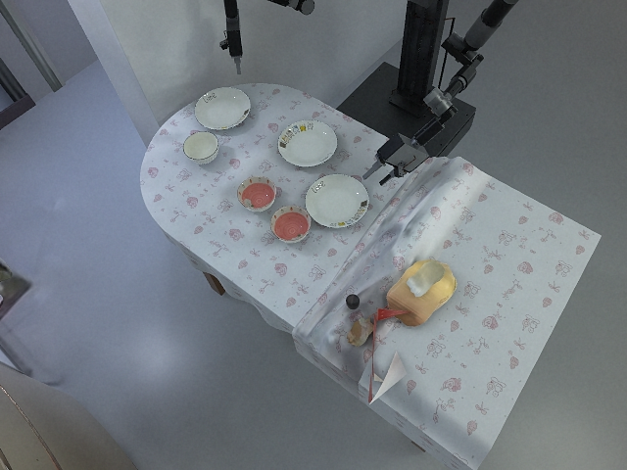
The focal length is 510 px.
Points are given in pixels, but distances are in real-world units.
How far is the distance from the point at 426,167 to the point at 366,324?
1.948 feet

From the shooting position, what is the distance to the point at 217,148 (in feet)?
5.60

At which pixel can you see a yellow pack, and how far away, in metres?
(431, 298), 1.343 metres

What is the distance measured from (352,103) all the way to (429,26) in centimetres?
50.0

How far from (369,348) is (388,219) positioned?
428 millimetres

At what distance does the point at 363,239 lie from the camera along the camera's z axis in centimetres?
157.0

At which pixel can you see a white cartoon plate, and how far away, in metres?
(214, 115), 1.855 metres

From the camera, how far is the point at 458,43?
1655mm

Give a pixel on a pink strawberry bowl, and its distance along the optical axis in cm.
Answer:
(261,194), 167.0 cm

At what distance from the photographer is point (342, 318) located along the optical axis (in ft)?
4.56

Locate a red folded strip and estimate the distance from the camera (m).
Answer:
[383,313], 1.341 m

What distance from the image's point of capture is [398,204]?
5.263 feet

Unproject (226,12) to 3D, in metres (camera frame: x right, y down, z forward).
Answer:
(-0.281, -0.724, 1.662)

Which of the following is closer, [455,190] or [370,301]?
[370,301]

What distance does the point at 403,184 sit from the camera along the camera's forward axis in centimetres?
166.9

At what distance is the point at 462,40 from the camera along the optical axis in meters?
1.64

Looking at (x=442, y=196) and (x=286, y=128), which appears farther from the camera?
(x=286, y=128)

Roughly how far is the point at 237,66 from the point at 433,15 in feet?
2.48

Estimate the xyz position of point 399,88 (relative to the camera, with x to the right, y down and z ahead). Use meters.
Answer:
(0.379, -0.647, 2.262)

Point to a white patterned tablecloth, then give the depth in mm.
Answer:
(405,227), 1497 mm

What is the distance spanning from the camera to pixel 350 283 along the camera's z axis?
1.48 metres

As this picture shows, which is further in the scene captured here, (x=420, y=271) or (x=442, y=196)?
(x=442, y=196)
